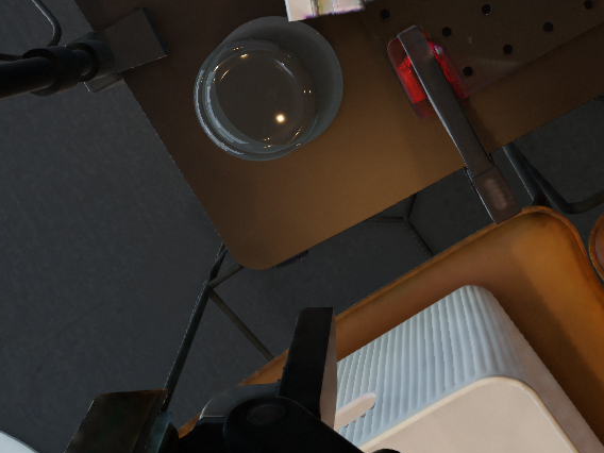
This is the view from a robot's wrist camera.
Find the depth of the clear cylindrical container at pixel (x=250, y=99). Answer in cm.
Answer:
36.9
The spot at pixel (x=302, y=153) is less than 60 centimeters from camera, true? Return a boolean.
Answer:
true
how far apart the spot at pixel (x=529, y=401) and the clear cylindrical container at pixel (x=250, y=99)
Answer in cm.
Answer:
35.2
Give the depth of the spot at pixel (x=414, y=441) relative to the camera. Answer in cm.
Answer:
60.6
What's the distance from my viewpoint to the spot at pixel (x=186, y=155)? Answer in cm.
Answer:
46.1
